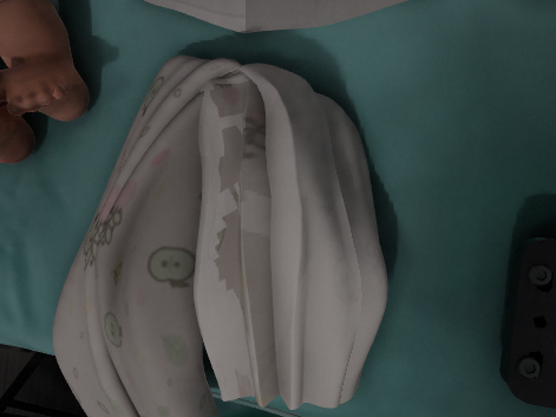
- Assess if the crumpled white cloth at (x=261, y=232) is at a larger distance from the camera than pixel (x=23, y=187).
- No.
- From this vantage point, how far off is pixel (x=416, y=371)? Roughly is fine. Write numbers in words.
- Twenty-one centimetres.
- What's the distance from my viewpoint to pixel (x=67, y=267)? Roughly is fine. Write numbers in words.
- Twenty-four centimetres.
- Ranking pixel (x=436, y=15) and pixel (x=63, y=232) by distance from the camera, which comes out farther?
- Pixel (x=63, y=232).
- I want to know how far pixel (x=364, y=148) is from the camera. Roughly is fine. Write numbers in words.
- Twenty-two centimetres.
